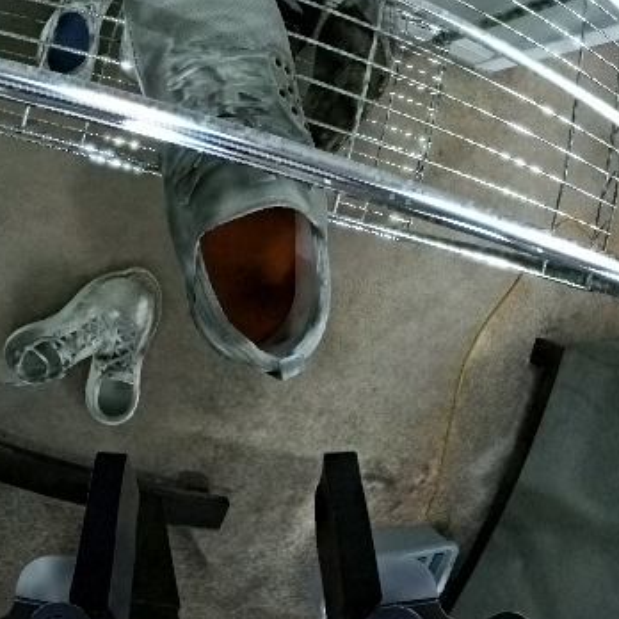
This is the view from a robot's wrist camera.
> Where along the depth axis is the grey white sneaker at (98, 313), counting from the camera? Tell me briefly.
827 mm from the camera.
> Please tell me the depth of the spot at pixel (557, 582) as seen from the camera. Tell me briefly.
Roughly 987 mm from the viewpoint.
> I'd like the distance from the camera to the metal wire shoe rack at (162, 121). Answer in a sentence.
The camera is 69 mm from the metal wire shoe rack at (162, 121).
